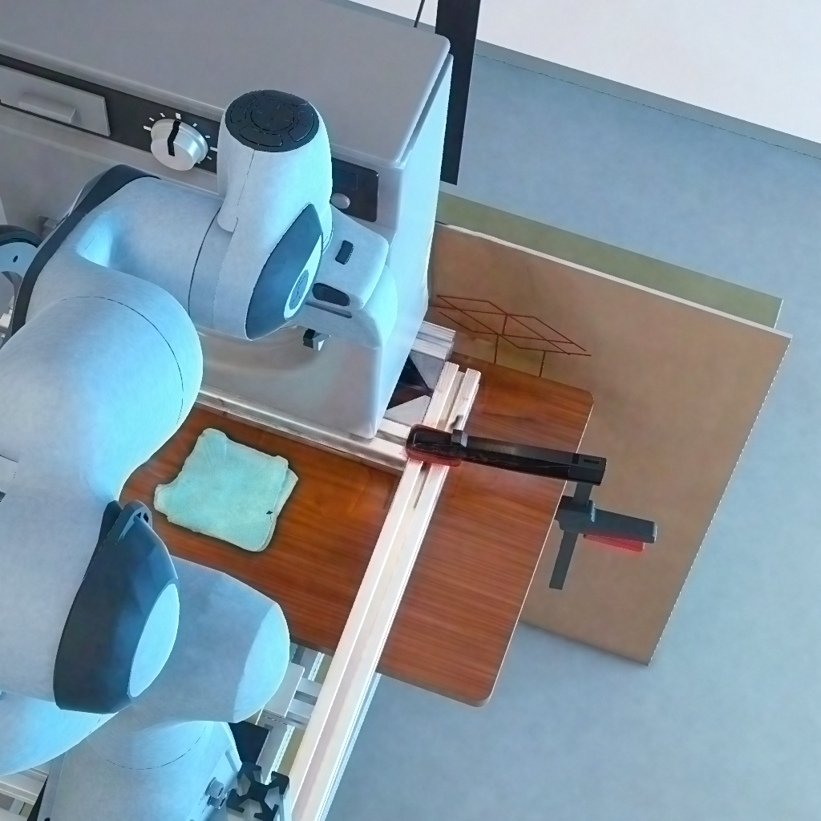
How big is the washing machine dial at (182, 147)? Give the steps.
Physical span ≈ 5.0 cm
Edge pixels: (150, 131), (204, 158)
Span in the image = √((204 − 150)² + (158 − 131)²) = 60 px
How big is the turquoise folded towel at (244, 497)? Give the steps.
Physical span ≈ 11.0 cm
Edge pixels: (181, 470), (279, 512)
Span in the image = √((279 − 181)² + (512 − 470)²) = 107 px
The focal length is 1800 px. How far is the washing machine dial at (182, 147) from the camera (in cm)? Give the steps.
Depth = focal length × physical span / span in the image = 1800 × 5.0 / 60 = 150.0 cm
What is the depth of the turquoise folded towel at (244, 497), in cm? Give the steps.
Depth = focal length × physical span / span in the image = 1800 × 11.0 / 107 = 185.0 cm
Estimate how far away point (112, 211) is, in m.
1.300
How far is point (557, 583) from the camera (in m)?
2.048
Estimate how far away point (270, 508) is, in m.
1.821
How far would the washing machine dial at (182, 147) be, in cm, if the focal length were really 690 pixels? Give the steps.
Depth = focal length × physical span / span in the image = 690 × 5.0 / 60 = 57.5 cm
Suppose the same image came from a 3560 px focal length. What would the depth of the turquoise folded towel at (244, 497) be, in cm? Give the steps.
Depth = focal length × physical span / span in the image = 3560 × 11.0 / 107 = 366.0 cm
